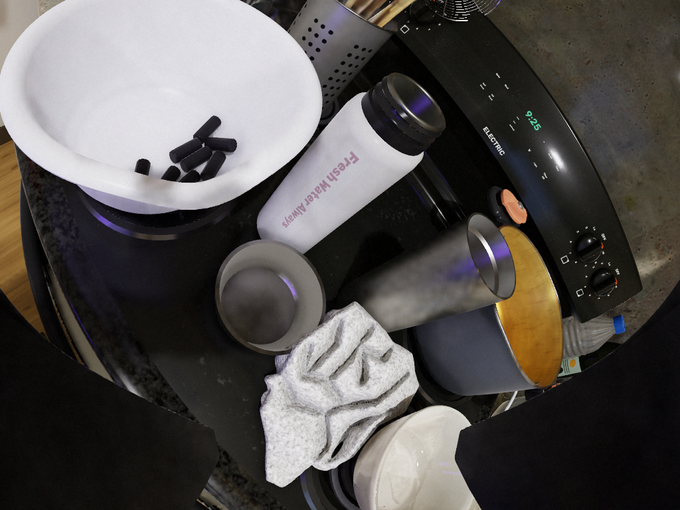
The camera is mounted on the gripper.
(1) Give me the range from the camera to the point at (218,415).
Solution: 252 millimetres from the camera.
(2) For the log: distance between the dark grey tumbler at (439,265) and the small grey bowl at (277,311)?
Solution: ~174 millimetres
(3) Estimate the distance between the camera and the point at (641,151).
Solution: Roughly 370 millimetres from the viewpoint.
